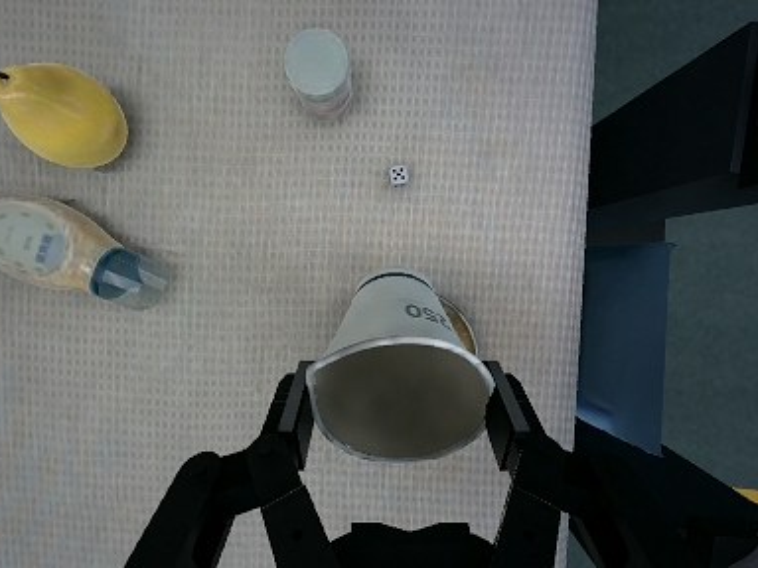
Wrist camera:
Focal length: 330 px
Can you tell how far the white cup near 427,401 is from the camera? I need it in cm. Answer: 17.1
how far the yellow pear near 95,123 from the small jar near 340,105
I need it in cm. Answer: 19.7
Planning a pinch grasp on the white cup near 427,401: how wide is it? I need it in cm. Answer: 7.1
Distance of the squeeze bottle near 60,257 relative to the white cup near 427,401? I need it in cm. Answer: 32.4
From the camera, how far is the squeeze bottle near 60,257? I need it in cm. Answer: 27.8
